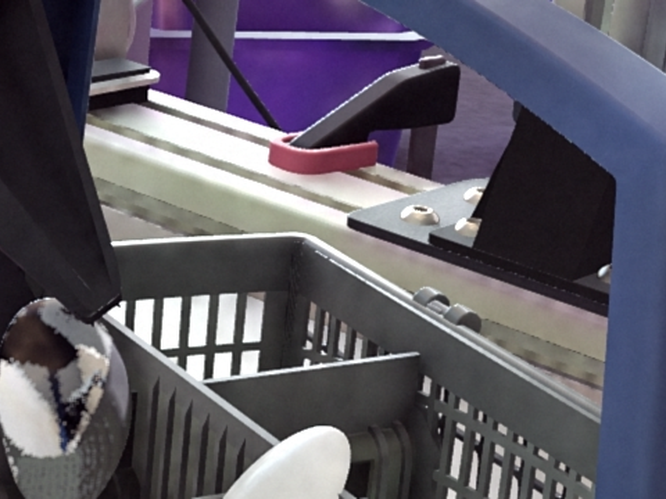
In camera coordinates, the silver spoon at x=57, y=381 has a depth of 43.6 cm.
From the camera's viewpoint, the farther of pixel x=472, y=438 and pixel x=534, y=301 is pixel x=534, y=301.
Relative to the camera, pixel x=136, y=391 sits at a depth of 45.0 cm.
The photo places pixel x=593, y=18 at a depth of 76.1 cm.
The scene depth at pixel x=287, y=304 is 53.2 cm.
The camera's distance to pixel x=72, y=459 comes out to 43.3 cm.
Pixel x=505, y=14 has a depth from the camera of 32.9 cm.
